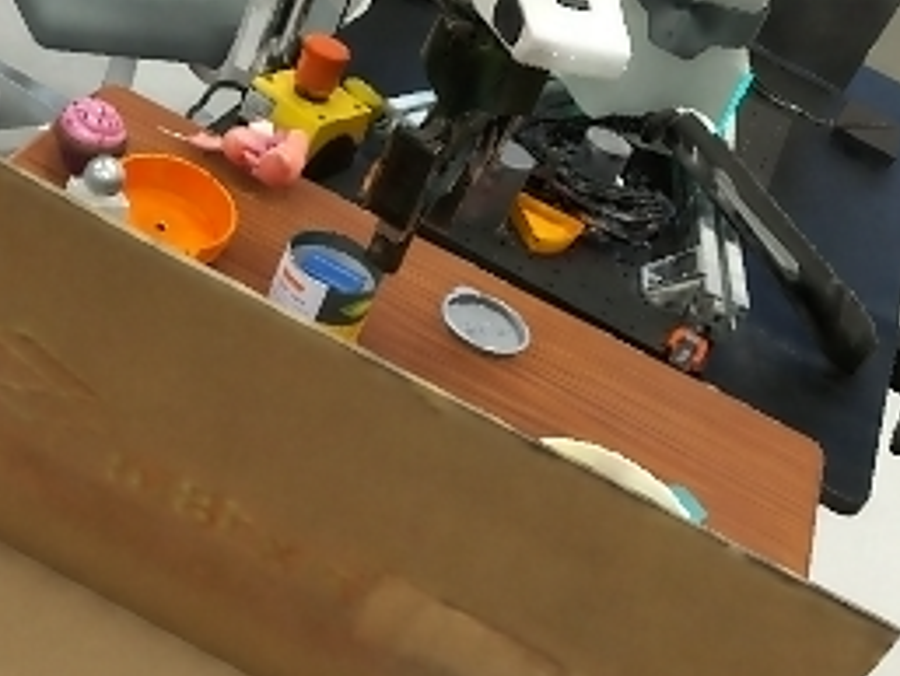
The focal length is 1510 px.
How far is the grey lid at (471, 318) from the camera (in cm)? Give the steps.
True span ≈ 6.9 cm
Opposite edges: (441, 303), (526, 346)
Span in the image = √((526 - 441)² + (346 - 303)²) = 95 px
Distance = focal length · true span / span in the image = 1510 · 6.9 / 95 = 109.7 cm
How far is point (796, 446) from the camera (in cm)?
109.5
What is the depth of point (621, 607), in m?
0.754
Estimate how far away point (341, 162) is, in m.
1.252
